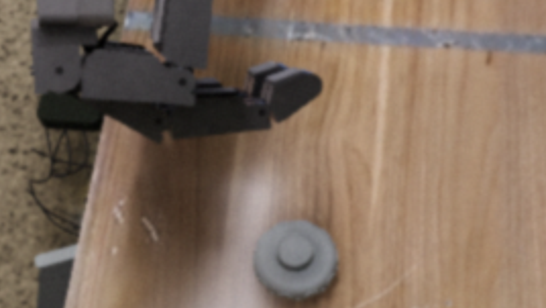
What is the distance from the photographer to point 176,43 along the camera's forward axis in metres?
0.436

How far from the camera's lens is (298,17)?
79.4 cm

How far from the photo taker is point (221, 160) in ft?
2.385

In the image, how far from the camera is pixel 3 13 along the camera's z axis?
193.1 centimetres

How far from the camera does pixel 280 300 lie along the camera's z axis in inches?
26.21

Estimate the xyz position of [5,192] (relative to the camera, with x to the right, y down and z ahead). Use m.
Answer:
(-0.493, 0.071, 1.718)

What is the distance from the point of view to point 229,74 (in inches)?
30.21

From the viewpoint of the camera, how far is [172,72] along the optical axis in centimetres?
43.7

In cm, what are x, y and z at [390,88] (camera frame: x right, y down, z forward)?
(9.2, -5.1, 75.4)

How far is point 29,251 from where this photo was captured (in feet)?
5.427

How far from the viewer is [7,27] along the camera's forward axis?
1912mm

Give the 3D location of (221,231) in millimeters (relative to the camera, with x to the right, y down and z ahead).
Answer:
(-39, 58, 696)
